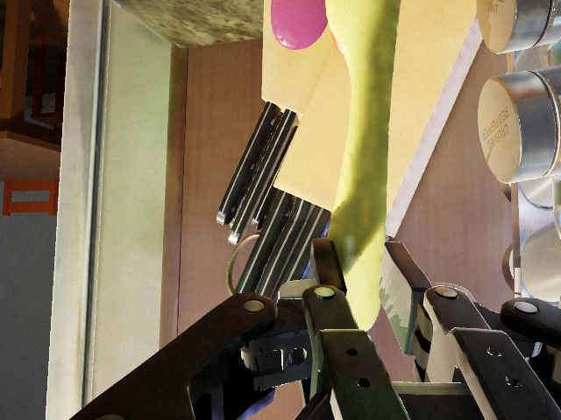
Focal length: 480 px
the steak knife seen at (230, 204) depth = 380 mm
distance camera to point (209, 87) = 542 mm
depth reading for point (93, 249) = 617 mm
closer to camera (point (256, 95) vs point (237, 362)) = point (237, 362)
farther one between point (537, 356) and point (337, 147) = point (337, 147)
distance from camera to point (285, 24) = 193 mm
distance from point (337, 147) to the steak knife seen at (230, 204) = 96 mm
